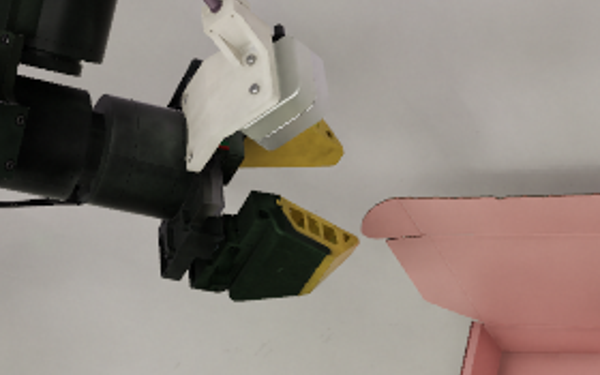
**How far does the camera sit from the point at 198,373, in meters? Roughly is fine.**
1.05

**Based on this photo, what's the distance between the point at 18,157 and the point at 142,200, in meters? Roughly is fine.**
0.07

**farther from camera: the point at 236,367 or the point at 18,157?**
point at 236,367

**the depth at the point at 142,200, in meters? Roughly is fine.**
0.76

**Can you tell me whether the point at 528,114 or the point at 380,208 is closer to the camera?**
point at 380,208

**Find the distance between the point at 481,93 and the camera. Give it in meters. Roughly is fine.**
1.09

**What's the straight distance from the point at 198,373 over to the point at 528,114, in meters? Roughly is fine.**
0.29

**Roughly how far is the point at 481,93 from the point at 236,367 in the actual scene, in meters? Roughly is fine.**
0.26

